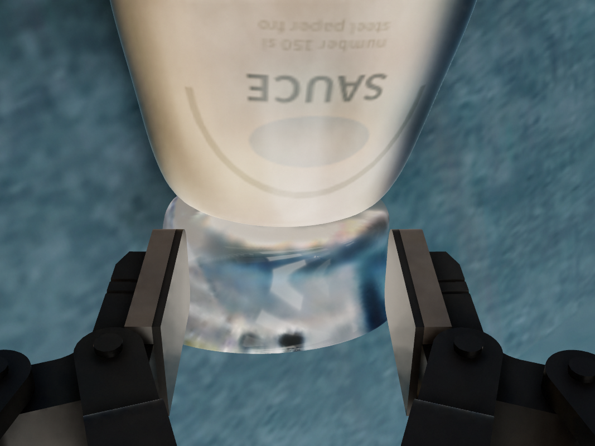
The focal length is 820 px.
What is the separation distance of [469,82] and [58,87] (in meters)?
0.121

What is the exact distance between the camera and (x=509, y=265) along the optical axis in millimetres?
288

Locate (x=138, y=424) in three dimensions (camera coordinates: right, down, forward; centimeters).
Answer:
(-2.3, 2.9, 11.9)

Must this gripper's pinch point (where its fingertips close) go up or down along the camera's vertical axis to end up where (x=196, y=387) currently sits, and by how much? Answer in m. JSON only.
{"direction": "down", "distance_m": 0.047}

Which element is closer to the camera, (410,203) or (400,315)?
(400,315)

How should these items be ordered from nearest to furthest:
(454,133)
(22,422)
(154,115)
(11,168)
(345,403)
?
(22,422), (154,115), (11,168), (454,133), (345,403)

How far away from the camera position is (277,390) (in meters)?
0.297

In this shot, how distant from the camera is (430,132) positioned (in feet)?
0.836

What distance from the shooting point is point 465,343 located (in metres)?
0.141

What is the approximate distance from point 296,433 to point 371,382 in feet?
0.115

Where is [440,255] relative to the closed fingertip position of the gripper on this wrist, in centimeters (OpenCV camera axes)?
(3.3, -0.5, -0.5)

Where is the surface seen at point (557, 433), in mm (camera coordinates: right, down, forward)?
(44, 35, 137)

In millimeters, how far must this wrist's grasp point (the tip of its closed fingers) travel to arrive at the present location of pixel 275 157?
31

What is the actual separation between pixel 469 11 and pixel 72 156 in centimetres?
11.7

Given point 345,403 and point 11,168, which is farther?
point 345,403

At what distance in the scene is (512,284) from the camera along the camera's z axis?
0.293 metres

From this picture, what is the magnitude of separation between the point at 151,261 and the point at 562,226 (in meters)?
0.170

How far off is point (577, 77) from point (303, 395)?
14.5 cm

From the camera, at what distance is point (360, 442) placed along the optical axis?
1.046 ft

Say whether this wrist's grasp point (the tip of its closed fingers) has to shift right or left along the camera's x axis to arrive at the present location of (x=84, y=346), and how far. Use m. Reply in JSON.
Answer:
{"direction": "left", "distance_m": 0.035}

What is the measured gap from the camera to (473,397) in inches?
5.18

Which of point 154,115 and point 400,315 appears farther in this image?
point 154,115

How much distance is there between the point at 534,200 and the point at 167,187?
12.3 centimetres

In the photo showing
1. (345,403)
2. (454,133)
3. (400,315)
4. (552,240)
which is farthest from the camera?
(345,403)

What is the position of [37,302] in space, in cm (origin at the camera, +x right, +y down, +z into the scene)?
(-8.2, 2.5, 25.7)

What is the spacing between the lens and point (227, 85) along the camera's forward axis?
185mm

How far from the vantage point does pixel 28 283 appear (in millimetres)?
253
